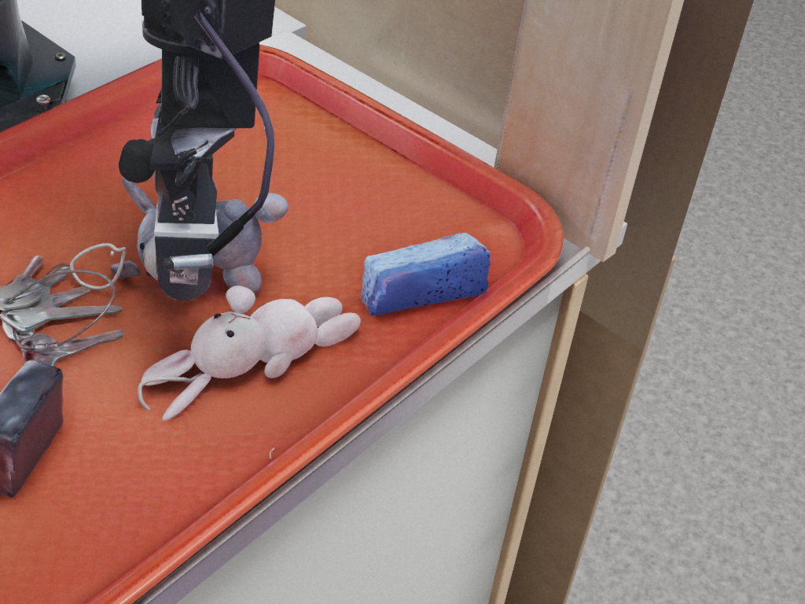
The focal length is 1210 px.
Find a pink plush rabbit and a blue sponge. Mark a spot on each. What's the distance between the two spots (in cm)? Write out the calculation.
Pink plush rabbit: at (236, 355), depth ~ 59.0 cm
Blue sponge: at (395, 272), depth ~ 63.7 cm
Gap in the image plane ~ 8.8 cm
Depth gap = 63.7 - 59.0 = 4.7 cm
Distance = sqrt(gap in the image plane**2 + depth gap**2) = sqrt(8.8**2 + 4.7**2) = 10.0 cm
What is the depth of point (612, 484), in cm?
155.1
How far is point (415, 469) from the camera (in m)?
0.710
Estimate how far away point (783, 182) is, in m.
2.075
